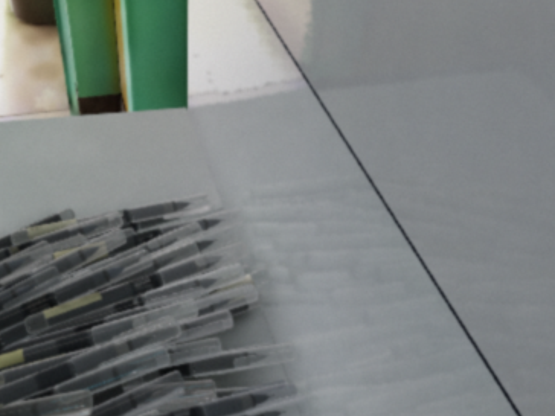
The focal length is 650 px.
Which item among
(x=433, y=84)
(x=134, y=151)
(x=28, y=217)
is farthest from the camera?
(x=134, y=151)

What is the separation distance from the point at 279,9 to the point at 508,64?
0.174 metres

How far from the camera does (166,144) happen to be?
548 mm

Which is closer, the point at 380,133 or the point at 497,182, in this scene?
the point at 497,182

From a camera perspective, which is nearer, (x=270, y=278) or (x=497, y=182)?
(x=497, y=182)

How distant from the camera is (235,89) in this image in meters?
0.416

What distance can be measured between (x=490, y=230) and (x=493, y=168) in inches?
0.68

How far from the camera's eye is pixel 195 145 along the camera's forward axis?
0.552 metres

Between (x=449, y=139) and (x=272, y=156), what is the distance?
173 millimetres

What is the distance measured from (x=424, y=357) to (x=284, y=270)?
0.489 feet

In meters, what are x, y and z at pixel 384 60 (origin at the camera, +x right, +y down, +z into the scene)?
(0.036, -0.050, 0.227)

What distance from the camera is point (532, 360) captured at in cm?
17.1

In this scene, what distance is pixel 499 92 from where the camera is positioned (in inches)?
6.76

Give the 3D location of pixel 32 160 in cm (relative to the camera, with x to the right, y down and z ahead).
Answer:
(-19.6, -3.8, 50.9)

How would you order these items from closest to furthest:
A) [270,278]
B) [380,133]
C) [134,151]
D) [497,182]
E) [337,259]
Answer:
[497,182] → [380,133] → [337,259] → [270,278] → [134,151]

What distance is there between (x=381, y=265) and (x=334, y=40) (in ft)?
0.299

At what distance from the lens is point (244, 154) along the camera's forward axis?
415 millimetres

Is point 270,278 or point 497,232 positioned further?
point 270,278

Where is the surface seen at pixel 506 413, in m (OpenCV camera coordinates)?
(0.063, 0.057, 0.184)

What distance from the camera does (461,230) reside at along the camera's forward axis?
195 millimetres

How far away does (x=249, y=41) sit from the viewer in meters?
0.375

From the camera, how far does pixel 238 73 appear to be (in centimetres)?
40.5

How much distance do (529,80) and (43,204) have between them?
0.391 meters
